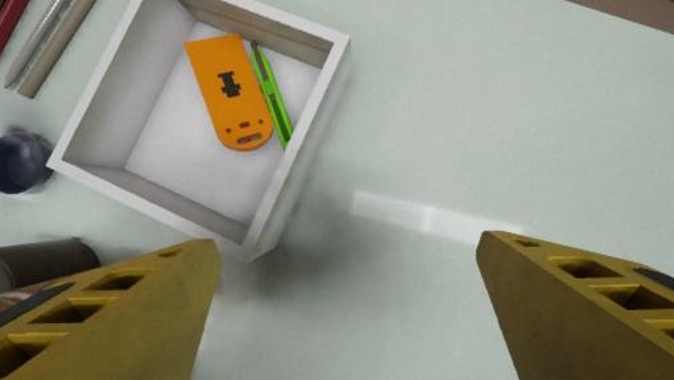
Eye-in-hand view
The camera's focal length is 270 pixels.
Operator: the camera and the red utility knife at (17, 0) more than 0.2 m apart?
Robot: Yes.
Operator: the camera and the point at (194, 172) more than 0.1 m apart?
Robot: Yes.
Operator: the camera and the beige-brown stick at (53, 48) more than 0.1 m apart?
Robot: Yes.
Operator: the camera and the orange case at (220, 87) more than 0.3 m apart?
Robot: No.
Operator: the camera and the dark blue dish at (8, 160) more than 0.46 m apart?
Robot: No.
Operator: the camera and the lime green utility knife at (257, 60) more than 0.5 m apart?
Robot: No.
